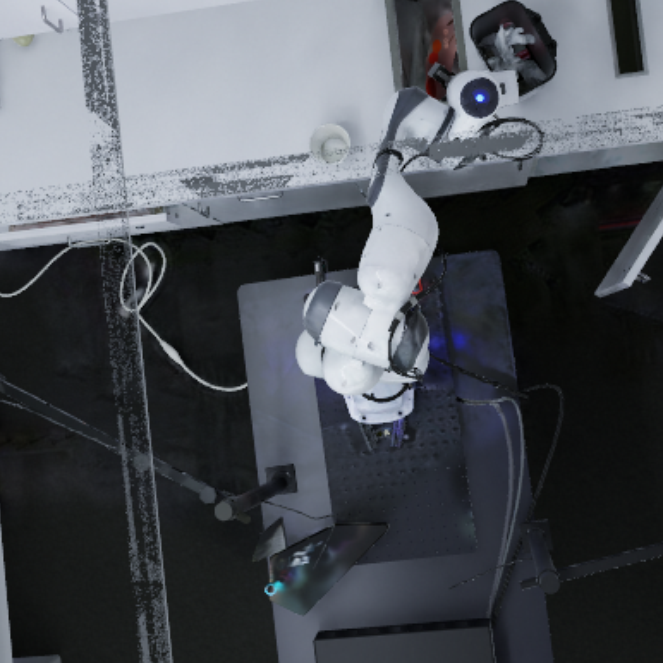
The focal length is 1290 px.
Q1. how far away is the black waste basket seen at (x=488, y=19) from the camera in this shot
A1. ~2.72 m

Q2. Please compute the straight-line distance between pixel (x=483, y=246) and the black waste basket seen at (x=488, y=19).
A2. ~1.05 m

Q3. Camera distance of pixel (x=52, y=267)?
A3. ~3.82 m

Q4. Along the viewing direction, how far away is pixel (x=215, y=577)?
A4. ~3.76 m

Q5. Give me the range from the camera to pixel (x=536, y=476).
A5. ~3.66 m

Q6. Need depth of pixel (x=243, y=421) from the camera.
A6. ~3.75 m

